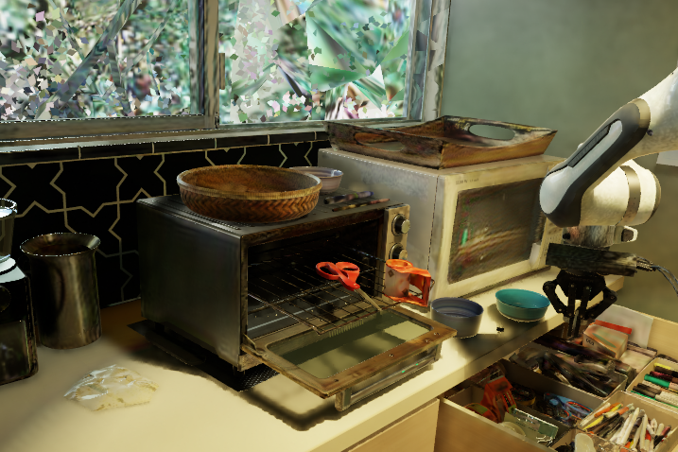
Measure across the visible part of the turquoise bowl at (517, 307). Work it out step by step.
True size: about 10.5 cm
Edges: (496, 300), (546, 310)
Size in the image = sqrt((546 - 496)^2 + (310 - 300)^2) = 51 px
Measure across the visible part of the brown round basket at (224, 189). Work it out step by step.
True size: about 22.9 cm
Edges: (180, 193), (318, 193)
Size in the image = 318 - 180 = 138 px
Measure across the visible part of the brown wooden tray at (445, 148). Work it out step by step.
True size: about 56.7 cm
Edges: (331, 147), (553, 138)
Size in the image = sqrt((553 - 331)^2 + (147 - 138)^2) = 222 px
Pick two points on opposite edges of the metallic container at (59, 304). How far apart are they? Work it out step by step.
True size: about 21.6 cm
Edges: (58, 232), (60, 349)
Size in the image = sqrt((60 - 58)^2 + (349 - 232)^2) = 117 px
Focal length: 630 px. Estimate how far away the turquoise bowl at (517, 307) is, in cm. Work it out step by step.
Distance = focal length * true size / size in the image = 630 * 10.5 / 51 = 129.7 cm
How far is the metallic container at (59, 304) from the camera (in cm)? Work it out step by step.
Distance = focal length * true size / size in the image = 630 * 21.6 / 117 = 116.3 cm
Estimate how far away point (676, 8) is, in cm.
149.6
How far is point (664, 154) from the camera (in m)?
1.556
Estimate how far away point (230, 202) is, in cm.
100.4
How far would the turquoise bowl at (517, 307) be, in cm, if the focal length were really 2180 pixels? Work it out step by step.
Distance = focal length * true size / size in the image = 2180 * 10.5 / 51 = 448.8 cm
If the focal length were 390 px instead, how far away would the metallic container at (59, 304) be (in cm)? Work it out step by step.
Distance = focal length * true size / size in the image = 390 * 21.6 / 117 = 72.0 cm
